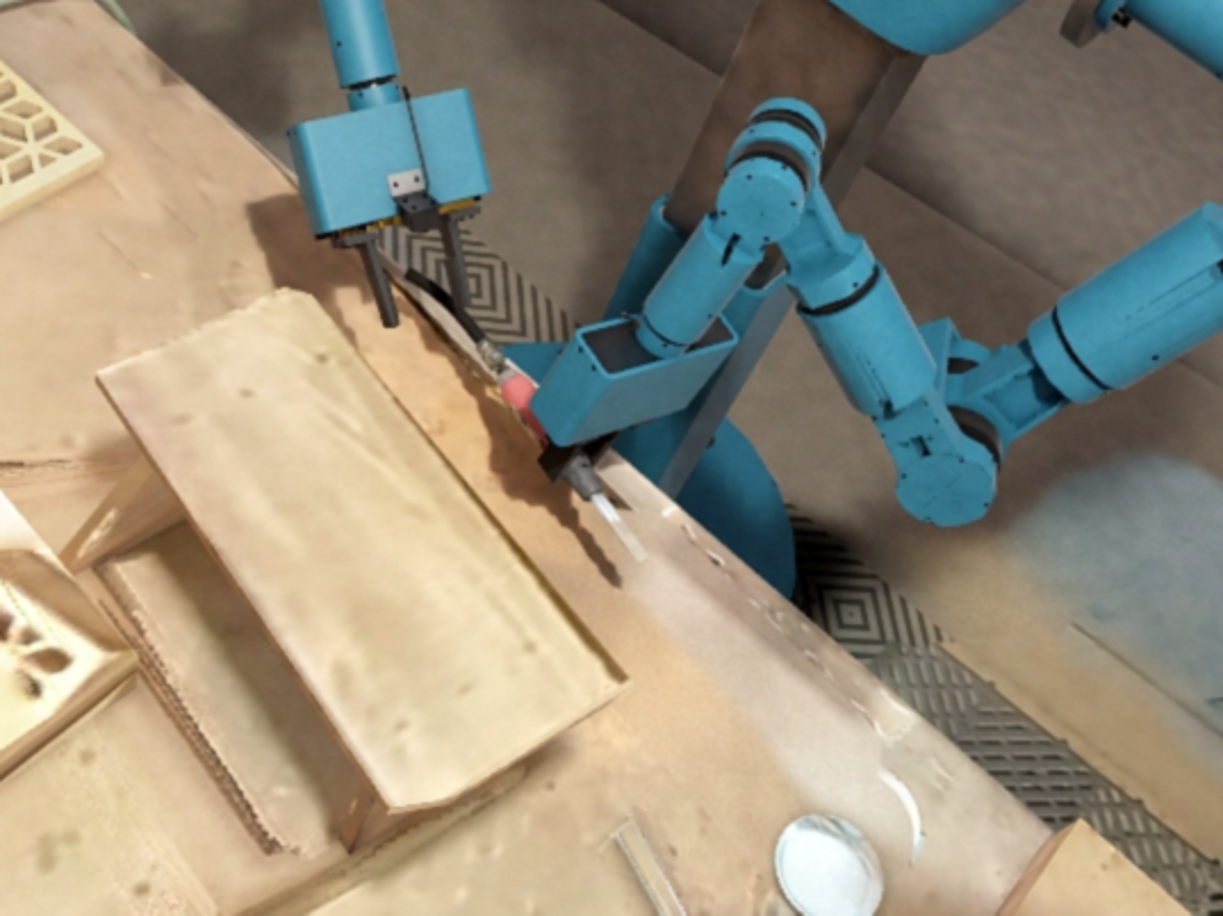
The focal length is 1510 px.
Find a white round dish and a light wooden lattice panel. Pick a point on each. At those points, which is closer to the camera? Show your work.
White round dish: pixel (839, 855), depth: about 117.9 cm
Light wooden lattice panel: pixel (17, 194), depth: about 133.8 cm
Compare the depths: 117.9 < 133.8
Answer: white round dish
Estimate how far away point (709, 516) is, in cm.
195.6
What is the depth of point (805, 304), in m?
1.063
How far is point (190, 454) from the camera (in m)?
1.027
